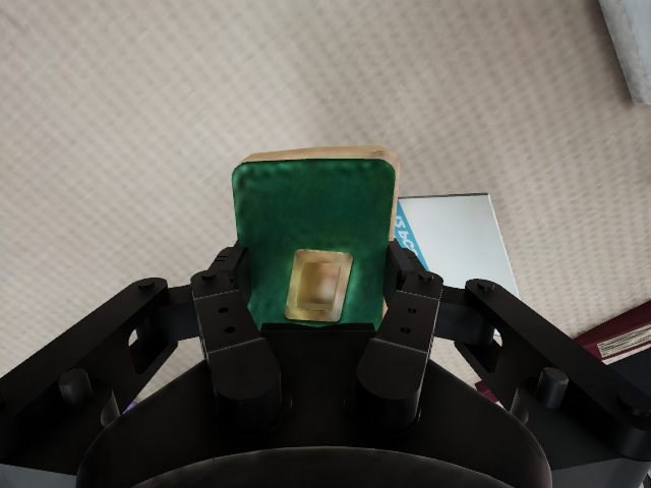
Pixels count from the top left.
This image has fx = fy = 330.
<question>In this picture, how far from the camera is the spot at column 633, row 46? Give it in inches. Reply in plain English.</question>
<answer>Seen from the camera, the spot at column 633, row 46 lies at a depth of 9.1 inches.</answer>
<question>In this picture, how far from the camera is the spot at column 170, row 484? Give it in inches. Reply in plain English.</question>
<answer>Seen from the camera, the spot at column 170, row 484 lies at a depth of 1.2 inches.</answer>
<question>In this picture, how far from the camera is the spot at column 320, row 388? Give it in inches. Reply in plain English.</question>
<answer>Seen from the camera, the spot at column 320, row 388 lies at a depth of 2.7 inches.</answer>
<question>In this picture, how far from the camera is the spot at column 103, row 412? Give it in inches. Reply in plain English.</question>
<answer>Seen from the camera, the spot at column 103, row 412 lies at a depth of 2.8 inches.</answer>
